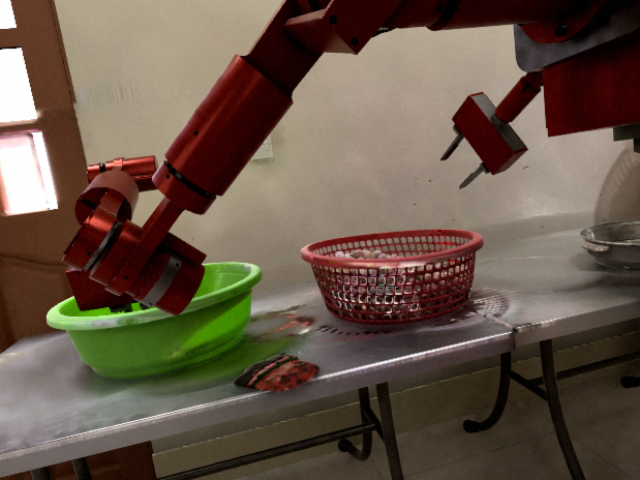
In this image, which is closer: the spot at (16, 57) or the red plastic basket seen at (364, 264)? From the camera's viewpoint, the closer of the spot at (16, 57) and the red plastic basket seen at (364, 264) is the red plastic basket seen at (364, 264).
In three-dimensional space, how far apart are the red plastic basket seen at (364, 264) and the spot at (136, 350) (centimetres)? The segment joining the red plastic basket seen at (364, 264) and the spot at (136, 350) has a length of 39.6 cm.
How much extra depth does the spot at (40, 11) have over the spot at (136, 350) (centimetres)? Taking the spot at (136, 350) as the reference, the spot at (40, 11) is farther away by 39.8 cm.
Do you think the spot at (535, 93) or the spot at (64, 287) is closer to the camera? Between the spot at (535, 93) and the spot at (64, 287), the lens is nearest to the spot at (535, 93).
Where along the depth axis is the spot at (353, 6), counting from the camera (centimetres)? The spot at (353, 6) sits 25.1 cm from the camera.
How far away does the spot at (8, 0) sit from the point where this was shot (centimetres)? The range from the camera to the spot at (8, 0) is 104.8 cm.
